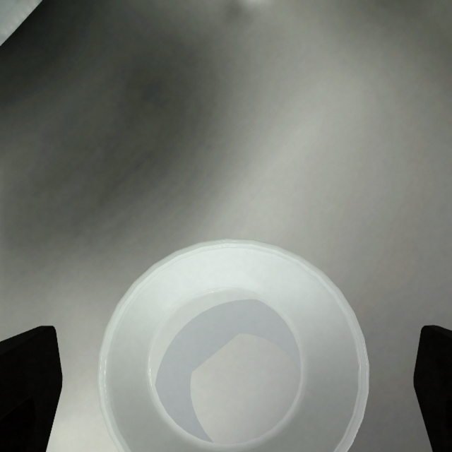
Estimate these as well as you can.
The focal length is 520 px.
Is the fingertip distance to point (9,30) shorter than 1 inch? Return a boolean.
false

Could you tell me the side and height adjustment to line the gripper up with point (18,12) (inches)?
1.5 left, 2.5 up

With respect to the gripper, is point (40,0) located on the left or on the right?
left

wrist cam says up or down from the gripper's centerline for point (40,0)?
up

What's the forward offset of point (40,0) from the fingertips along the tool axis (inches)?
0.5

